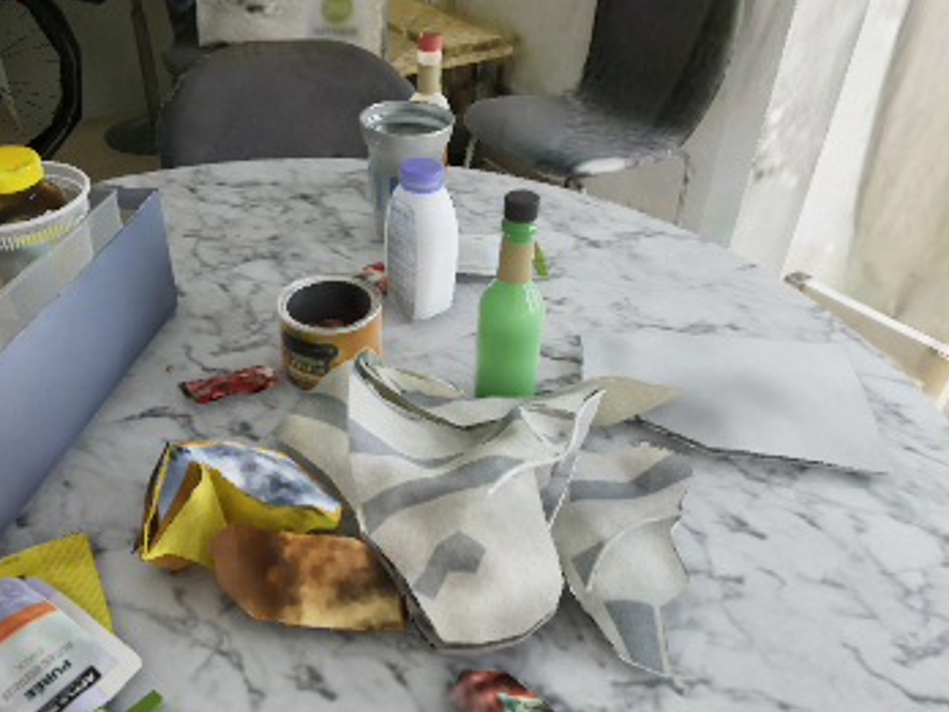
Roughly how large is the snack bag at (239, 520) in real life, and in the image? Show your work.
True size ≈ 16.3 cm
Edge pixels: (150, 475), (400, 603)
Apparent size = √((400 − 150)² + (603 − 475)²) = 281 px
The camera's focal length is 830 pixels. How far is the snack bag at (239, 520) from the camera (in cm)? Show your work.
Distance = focal length × true size / apparent size = 830 × 16.3 / 281 = 48.1 cm
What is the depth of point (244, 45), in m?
1.243
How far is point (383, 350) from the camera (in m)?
0.712
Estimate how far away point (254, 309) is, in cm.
76.2
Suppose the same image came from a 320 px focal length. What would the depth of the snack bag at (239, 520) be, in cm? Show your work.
Distance = focal length × true size / apparent size = 320 × 16.3 / 281 = 18.6 cm
